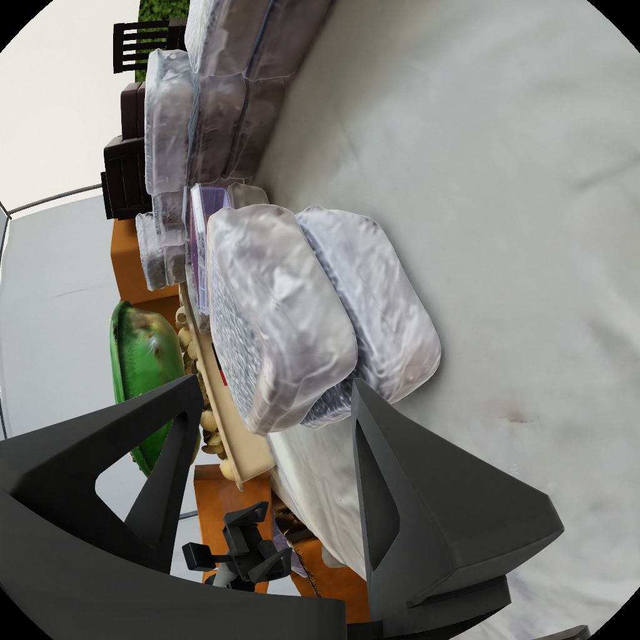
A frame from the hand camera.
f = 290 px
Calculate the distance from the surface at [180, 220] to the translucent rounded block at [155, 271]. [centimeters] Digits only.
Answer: 15.2
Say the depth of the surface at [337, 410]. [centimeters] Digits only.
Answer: 14.2
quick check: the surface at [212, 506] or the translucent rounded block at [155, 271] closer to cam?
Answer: translucent rounded block at [155, 271]
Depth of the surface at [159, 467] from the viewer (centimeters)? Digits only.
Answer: 7.5
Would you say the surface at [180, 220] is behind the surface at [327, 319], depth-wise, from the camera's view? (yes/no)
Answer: Yes
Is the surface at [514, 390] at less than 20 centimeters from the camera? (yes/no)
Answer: Yes
